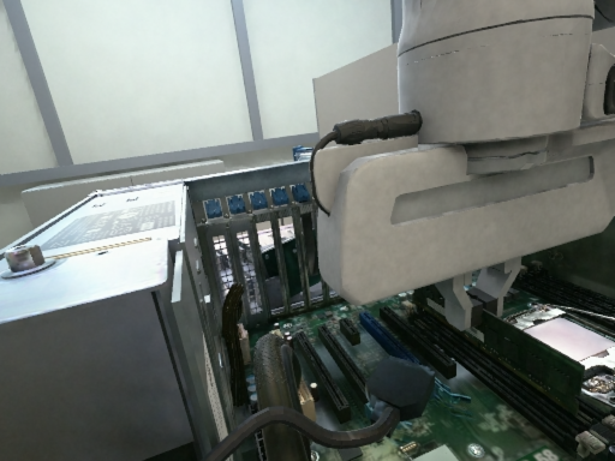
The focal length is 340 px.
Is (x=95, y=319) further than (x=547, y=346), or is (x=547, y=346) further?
(x=547, y=346)

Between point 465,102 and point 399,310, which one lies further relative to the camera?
point 399,310

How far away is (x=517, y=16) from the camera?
134mm

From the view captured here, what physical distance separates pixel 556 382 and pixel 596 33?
4.120ft

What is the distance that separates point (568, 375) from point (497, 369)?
6.5 cm

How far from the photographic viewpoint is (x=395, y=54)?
182.5cm

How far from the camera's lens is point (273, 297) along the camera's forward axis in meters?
0.379

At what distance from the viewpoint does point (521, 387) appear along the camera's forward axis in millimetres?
213

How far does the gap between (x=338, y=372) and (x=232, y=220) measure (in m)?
0.151

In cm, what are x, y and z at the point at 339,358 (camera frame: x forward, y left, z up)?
(25.1, -2.4, -9.6)

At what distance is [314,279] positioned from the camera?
41.7 cm

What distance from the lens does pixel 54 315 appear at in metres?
0.077

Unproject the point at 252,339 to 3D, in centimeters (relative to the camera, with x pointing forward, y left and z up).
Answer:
(30.6, 5.0, -9.9)

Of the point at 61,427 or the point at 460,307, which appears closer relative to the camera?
the point at 61,427

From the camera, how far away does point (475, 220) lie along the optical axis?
18.1 centimetres

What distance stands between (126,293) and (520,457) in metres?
0.211

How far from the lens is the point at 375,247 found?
0.537 ft
